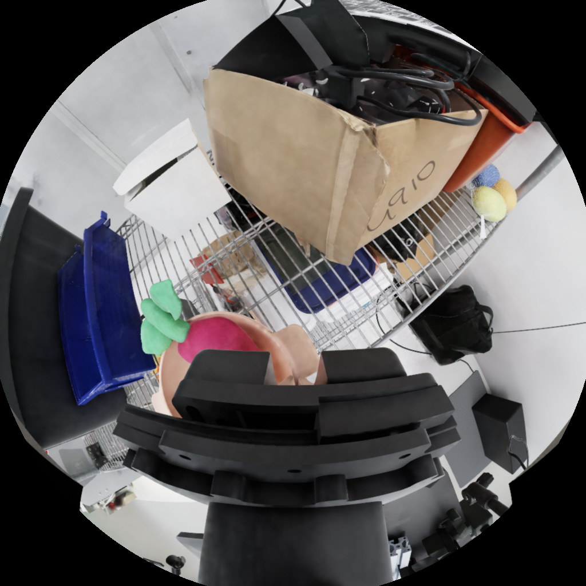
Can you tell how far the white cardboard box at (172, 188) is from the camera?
25.1 centimeters

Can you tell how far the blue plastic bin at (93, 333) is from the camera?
18.8 centimeters

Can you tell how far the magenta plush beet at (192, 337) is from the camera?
13.6 centimeters

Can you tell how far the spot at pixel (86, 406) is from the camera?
19.4 centimeters

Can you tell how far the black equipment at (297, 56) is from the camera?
8.6 centimeters

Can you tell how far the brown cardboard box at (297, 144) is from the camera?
16.0 centimeters

